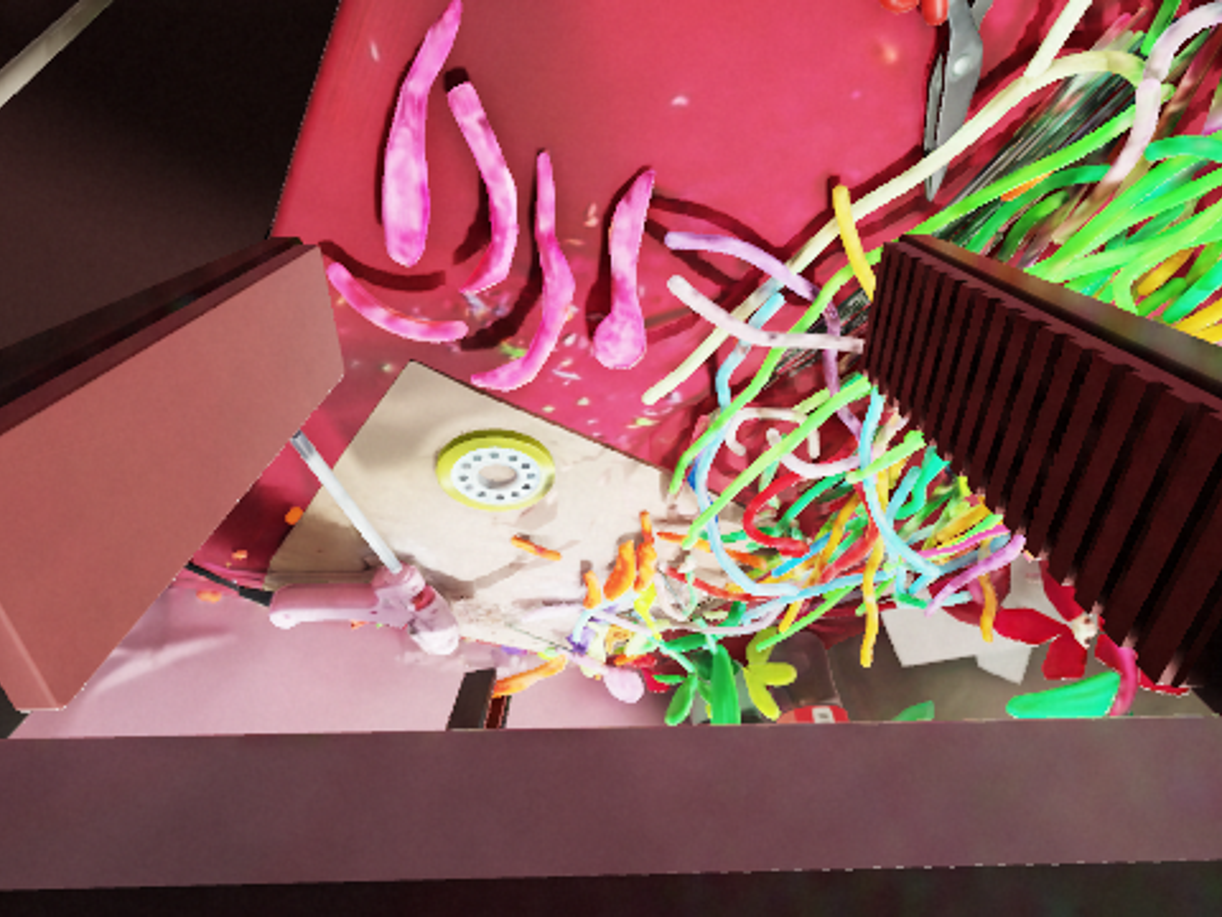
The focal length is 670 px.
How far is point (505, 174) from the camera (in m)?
0.238
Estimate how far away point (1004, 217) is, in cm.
27.0
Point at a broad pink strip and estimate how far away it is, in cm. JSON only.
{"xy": [627, 324], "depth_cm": 28.7}
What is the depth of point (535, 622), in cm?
54.6
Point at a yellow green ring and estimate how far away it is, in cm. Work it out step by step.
Position in the image: (502, 449)
Edge pixels: (435, 469), (554, 469)
Span in the image = 554 - 435 = 119 px
Physical span ≈ 6.6 cm
Depth = focal length · physical span / span in the image = 670 · 6.6 / 119 = 37.2 cm
